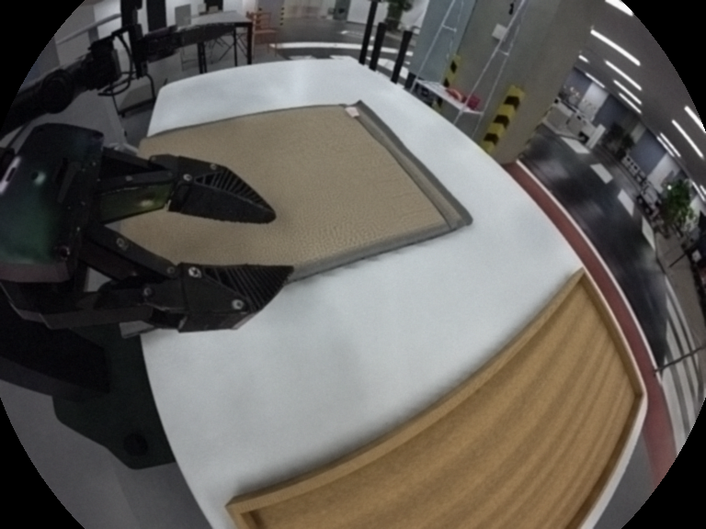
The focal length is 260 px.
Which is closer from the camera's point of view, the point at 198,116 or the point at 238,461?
the point at 238,461

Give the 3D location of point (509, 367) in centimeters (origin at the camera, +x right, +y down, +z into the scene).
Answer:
(15.3, 10.1, 20.8)

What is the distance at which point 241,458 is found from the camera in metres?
0.143

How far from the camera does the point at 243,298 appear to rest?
116 mm

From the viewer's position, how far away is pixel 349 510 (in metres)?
0.128

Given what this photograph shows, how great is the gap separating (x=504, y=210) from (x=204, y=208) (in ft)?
1.276

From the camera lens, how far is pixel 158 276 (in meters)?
0.091

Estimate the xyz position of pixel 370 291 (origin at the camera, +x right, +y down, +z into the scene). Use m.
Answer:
(0.016, 0.025, 0.237)

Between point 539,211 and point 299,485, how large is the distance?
506 millimetres

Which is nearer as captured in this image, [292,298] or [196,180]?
[196,180]

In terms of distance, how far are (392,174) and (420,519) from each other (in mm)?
372

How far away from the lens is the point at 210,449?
14.1 centimetres

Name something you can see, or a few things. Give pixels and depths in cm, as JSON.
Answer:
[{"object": "wooden tray", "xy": [408, 431], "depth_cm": 15.4}, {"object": "rack", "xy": [458, 106], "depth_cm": 154.0}]

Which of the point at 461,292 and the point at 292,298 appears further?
the point at 461,292

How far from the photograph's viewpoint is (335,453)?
15.9cm

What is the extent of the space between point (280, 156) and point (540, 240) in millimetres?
402

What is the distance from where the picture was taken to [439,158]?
38.8 centimetres

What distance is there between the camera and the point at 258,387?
17.6 centimetres
